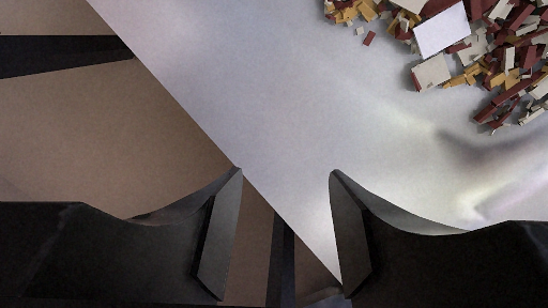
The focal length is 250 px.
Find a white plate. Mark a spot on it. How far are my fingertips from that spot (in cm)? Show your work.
Where the fingertips would meet: at (284, 166), depth: about 14.3 cm
White plate: at (427, 40), depth: about 18.6 cm
Forward = object depth - fingertip depth = 18.6 - 14.3 = 4.3 cm
Right of the fingertips: about 10.7 cm
Down from the fingertips: about -9.1 cm
Straight-line distance = sqrt(forward^2 + right^2 + down^2) = sqrt(4.3^2 + 10.7^2 + (-9.1)^2) = 14.7 cm
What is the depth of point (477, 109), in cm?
22.0
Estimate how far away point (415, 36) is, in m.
0.185
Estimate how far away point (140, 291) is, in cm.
5.2
